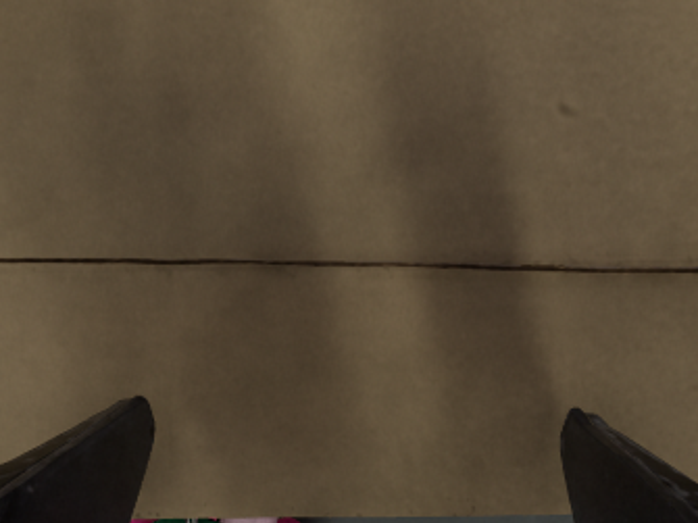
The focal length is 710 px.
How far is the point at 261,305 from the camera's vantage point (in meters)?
0.160

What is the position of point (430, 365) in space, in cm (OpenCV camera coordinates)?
(1.9, 2.4, 16.2)

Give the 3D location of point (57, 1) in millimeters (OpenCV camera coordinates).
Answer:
(-61, -55, 151)

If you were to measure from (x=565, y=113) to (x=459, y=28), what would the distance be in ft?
0.096

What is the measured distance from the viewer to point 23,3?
15.1 centimetres

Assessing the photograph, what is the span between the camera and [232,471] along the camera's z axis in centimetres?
16.8

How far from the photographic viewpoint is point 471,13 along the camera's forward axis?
5.88 inches

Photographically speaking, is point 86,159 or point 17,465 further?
point 86,159

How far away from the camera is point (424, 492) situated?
168 mm

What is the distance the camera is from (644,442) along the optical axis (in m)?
0.164

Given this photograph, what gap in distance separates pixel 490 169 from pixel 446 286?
0.090 ft

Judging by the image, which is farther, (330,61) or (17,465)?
(330,61)

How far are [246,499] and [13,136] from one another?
0.098 metres

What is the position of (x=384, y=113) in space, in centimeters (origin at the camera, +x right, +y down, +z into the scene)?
(0.8, -3.2, 15.3)

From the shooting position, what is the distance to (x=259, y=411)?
0.165 m

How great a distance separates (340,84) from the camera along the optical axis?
0.152 meters

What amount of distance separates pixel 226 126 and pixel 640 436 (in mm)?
118

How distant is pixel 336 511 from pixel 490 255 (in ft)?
0.233

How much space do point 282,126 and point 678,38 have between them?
8.6 centimetres

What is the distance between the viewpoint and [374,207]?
0.156 meters
